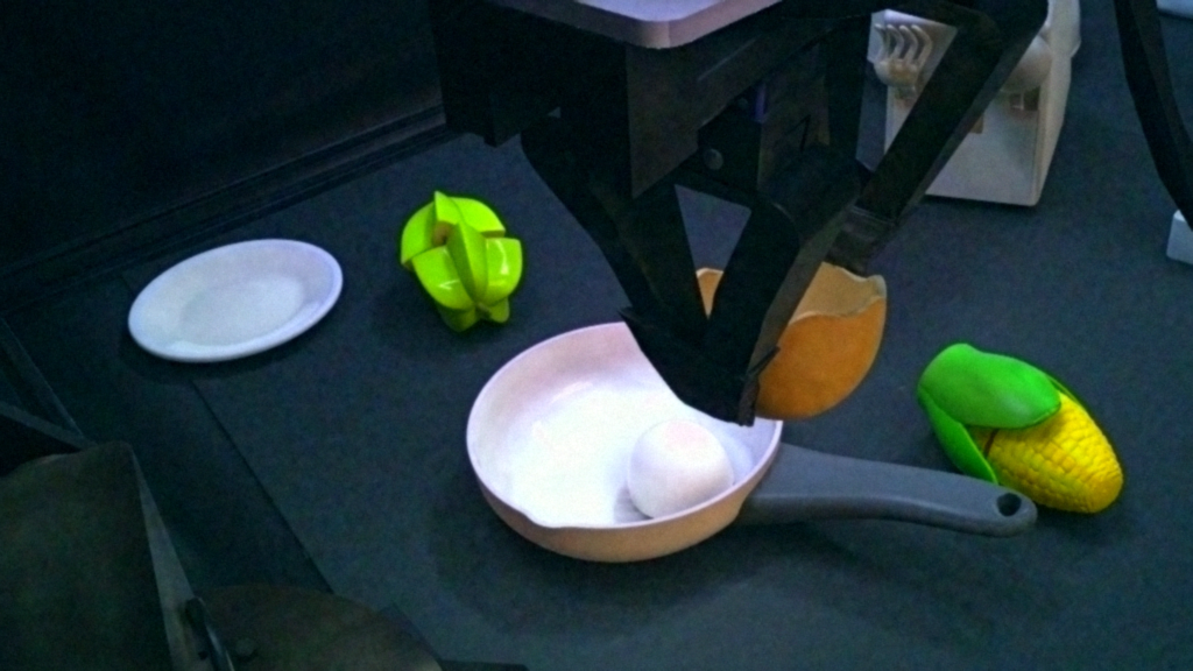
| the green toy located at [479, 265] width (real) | 4.7 cm. |
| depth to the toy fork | 56.4 cm. |
